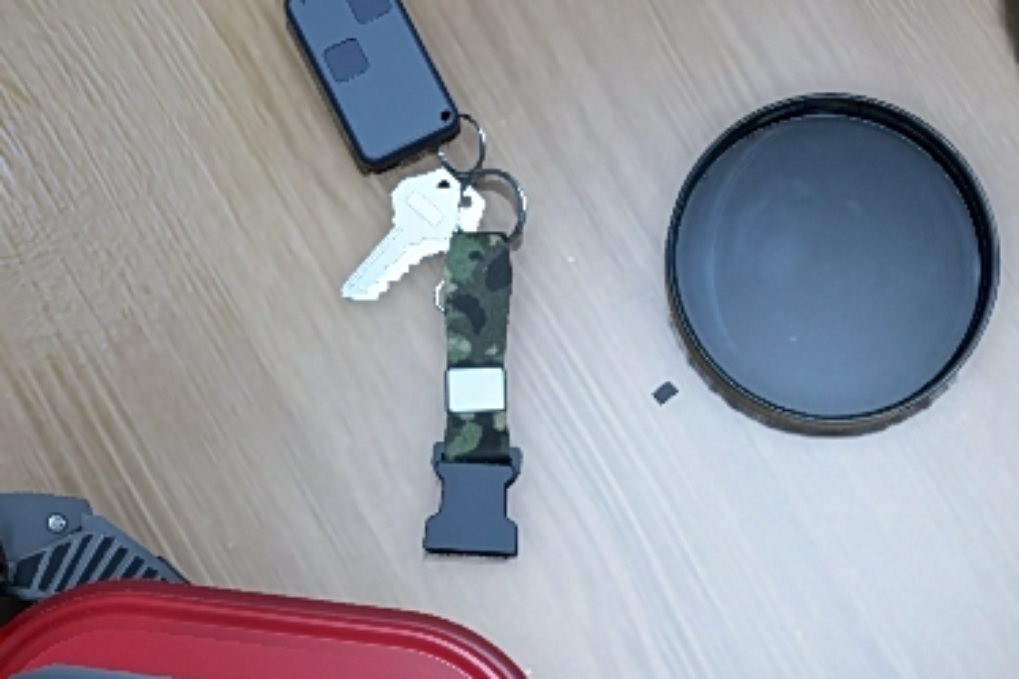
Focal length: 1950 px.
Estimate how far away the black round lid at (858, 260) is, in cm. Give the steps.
True size ≈ 10.0 cm
Opposite edges: (664, 260), (999, 260)
Apparent size = 999 − 664 = 335 px
Depth = focal length × true size / apparent size = 1950 × 10.0 / 335 = 58.2 cm
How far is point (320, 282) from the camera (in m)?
0.583
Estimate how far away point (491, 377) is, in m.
0.577
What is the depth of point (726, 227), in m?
0.589
